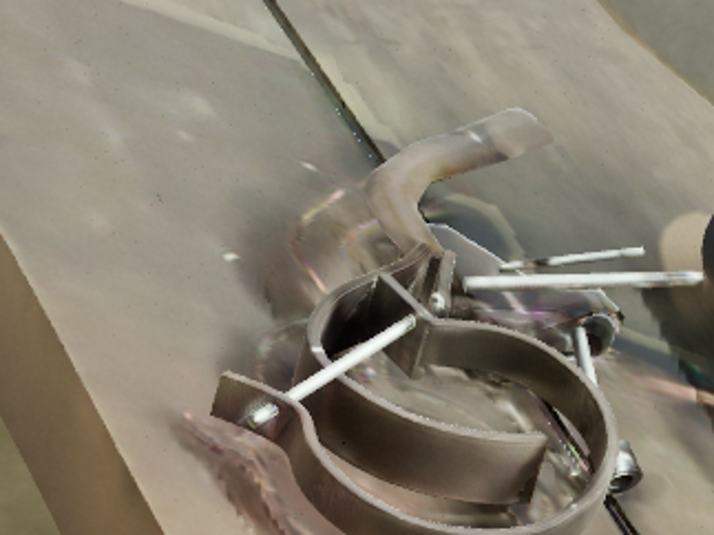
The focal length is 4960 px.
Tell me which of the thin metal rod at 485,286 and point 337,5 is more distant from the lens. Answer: Point 337,5.
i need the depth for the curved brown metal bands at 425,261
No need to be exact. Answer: 5 feet.
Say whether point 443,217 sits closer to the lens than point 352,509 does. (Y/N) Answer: N.
